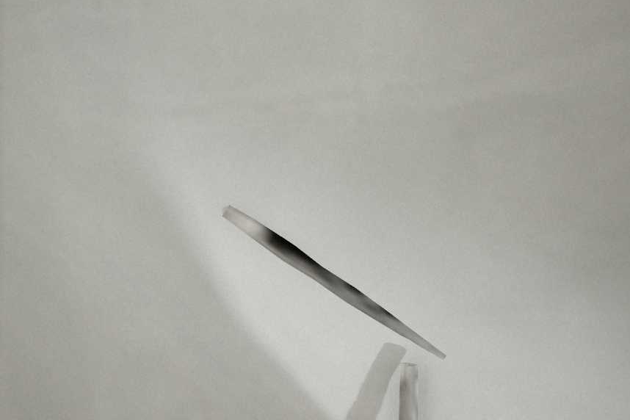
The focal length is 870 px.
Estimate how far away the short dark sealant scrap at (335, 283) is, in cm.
9.8
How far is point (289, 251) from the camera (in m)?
0.099
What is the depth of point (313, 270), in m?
0.099
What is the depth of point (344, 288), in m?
0.099
